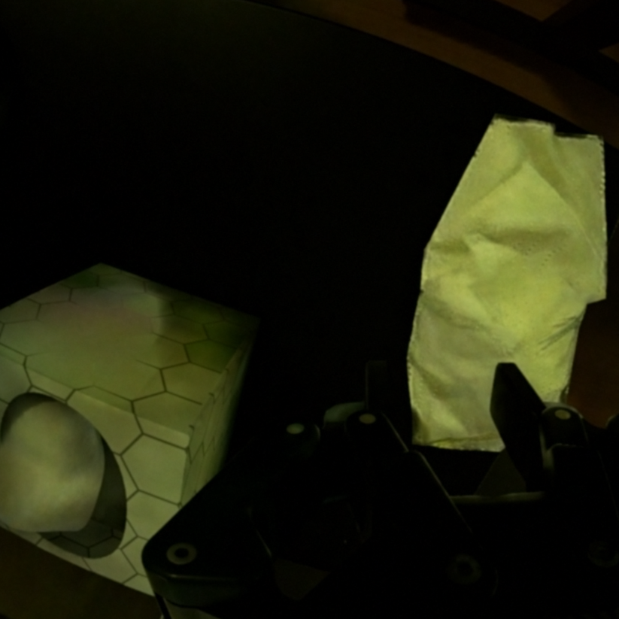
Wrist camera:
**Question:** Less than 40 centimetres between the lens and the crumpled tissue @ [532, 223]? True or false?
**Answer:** True.

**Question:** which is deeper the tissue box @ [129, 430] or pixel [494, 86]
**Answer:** Pixel [494, 86].

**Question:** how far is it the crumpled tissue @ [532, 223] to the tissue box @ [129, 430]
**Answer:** About 21.5 centimetres apart.

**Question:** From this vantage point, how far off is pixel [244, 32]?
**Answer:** That's 22.9 centimetres.

